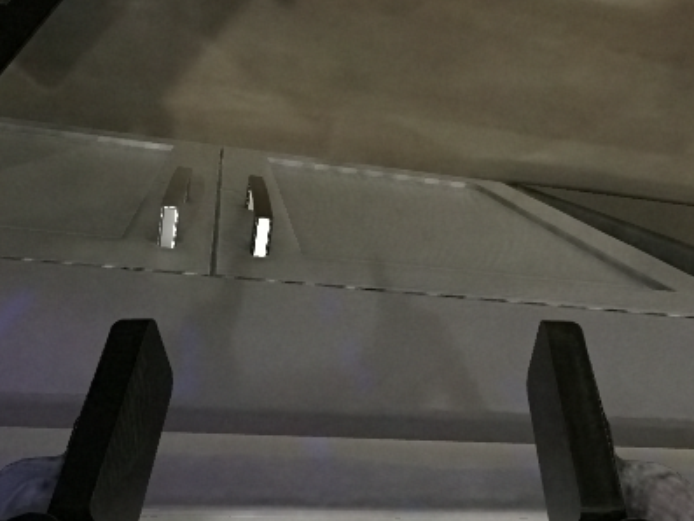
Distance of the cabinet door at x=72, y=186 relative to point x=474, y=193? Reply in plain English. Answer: About 21.0 inches.
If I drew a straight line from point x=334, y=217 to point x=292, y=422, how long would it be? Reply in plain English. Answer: I'd say 16.1 inches.
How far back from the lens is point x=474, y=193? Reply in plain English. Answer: I'd say 37.5 inches.
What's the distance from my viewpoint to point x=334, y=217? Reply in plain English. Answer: It's 26.1 inches away.
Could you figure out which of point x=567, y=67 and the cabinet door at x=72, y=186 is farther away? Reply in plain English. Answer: Point x=567, y=67 is further away.
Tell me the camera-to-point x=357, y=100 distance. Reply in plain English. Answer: About 42.8 inches.
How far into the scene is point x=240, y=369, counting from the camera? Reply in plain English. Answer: 12.0 inches.
